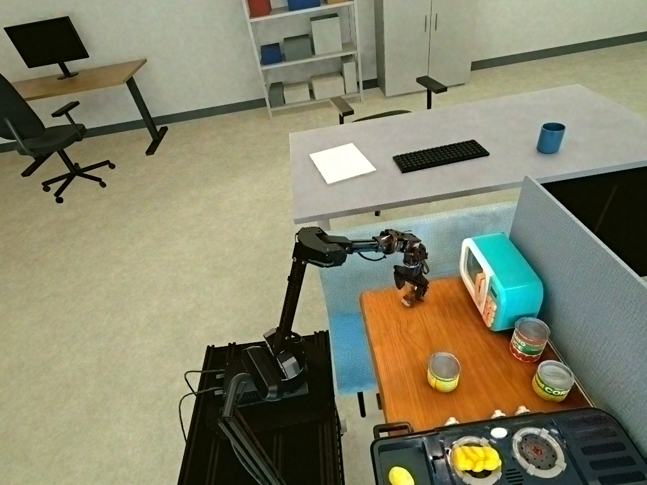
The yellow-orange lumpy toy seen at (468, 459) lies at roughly 0.641 m from the camera.
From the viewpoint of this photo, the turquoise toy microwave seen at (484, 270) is 0.869 m away.
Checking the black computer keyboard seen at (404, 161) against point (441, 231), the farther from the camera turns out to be the black computer keyboard seen at (404, 161).
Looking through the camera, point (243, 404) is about 0.822 m away.
